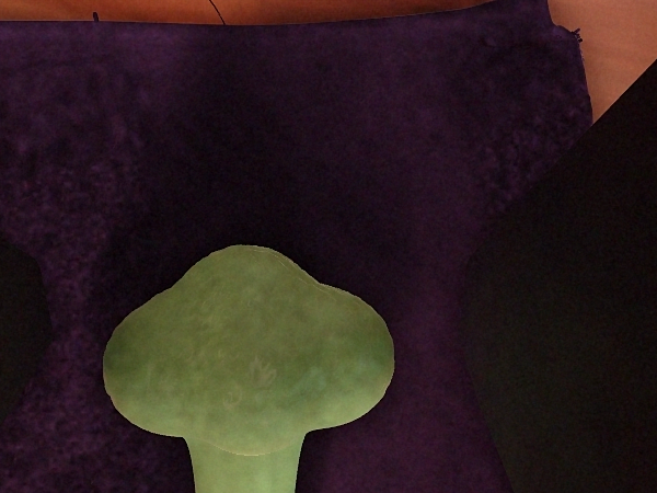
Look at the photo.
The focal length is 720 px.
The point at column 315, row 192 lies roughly 2 cm from the fingertips.
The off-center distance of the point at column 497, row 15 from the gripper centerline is 3 cm to the right.
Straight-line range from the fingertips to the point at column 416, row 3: 6 cm.
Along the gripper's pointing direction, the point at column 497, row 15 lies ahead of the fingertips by 3 cm.
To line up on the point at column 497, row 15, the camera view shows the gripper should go up.
